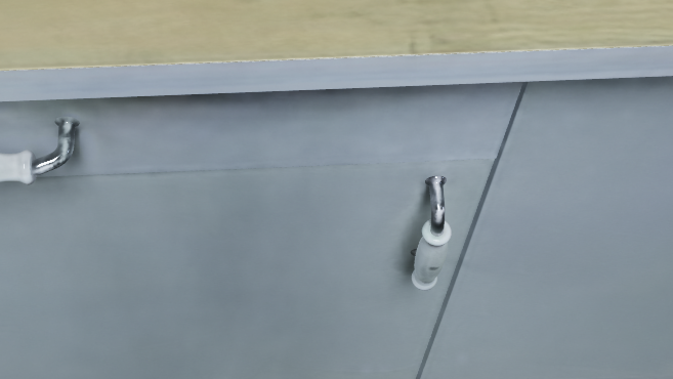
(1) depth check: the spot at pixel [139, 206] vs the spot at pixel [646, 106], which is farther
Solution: spot at pixel [139, 206]
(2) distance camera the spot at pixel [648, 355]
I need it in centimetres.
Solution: 108.4
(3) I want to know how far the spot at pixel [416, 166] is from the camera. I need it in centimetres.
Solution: 61.8
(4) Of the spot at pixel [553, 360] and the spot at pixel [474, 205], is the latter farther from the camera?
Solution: no
